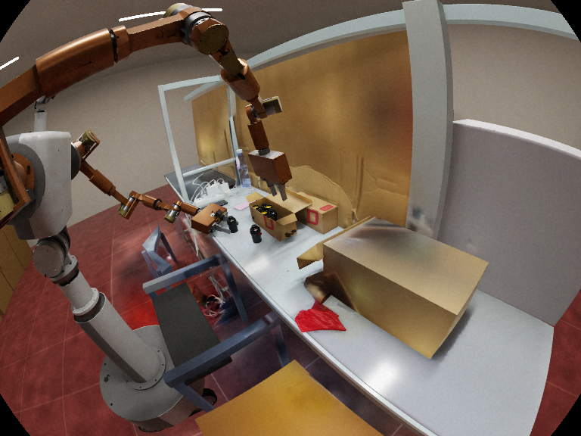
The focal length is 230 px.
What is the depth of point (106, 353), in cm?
58.2
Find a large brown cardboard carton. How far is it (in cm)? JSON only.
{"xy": [368, 260], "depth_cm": 46.2}
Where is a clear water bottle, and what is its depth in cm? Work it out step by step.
Location: (242, 162)
Opposite edges: (239, 153), (246, 187)
Span in pixels = √((246 - 239)² + (187 - 153)²) = 35 px
Real span ≈ 20.8 cm
Depth = focal length · real span / span in pixels = 230 · 20.8 / 35 = 136.7 cm
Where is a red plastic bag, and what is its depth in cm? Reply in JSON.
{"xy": [302, 319], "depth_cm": 50.9}
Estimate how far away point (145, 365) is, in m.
0.700
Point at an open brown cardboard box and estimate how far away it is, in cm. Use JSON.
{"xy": [273, 228], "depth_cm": 83.6}
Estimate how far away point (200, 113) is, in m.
1.746
